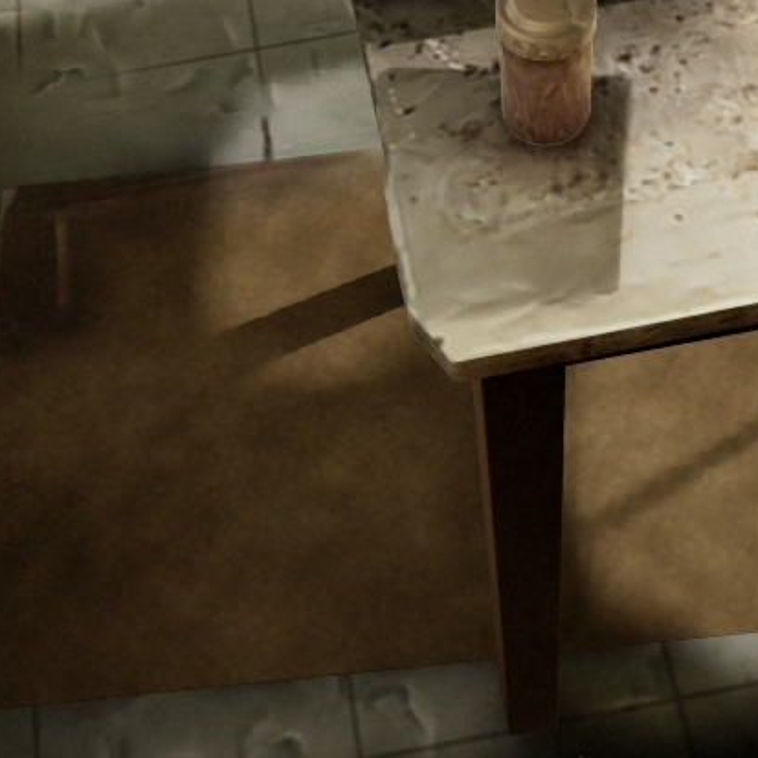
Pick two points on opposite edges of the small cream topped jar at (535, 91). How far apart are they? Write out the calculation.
True size ≈ 4.4 cm
Endpoints: (501, 91), (590, 91)
Apparent size = 590 - 501 = 89 px
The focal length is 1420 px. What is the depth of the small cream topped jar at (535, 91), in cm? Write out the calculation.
Depth = focal length · true size / apparent size = 1420 · 4.4 / 89 = 70.2 cm
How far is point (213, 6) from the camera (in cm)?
180.3
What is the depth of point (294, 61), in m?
1.744
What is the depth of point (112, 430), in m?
1.486
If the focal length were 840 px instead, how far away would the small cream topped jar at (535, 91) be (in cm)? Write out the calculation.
Depth = focal length · true size / apparent size = 840 · 4.4 / 89 = 41.5 cm
